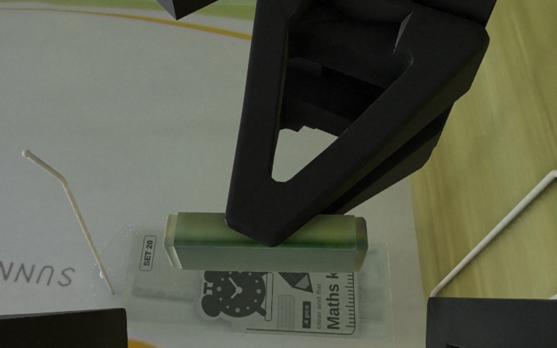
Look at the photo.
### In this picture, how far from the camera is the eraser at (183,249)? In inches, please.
Around 5.0in.

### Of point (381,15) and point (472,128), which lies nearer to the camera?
point (381,15)

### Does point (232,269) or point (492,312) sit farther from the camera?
Point (232,269) is deeper.

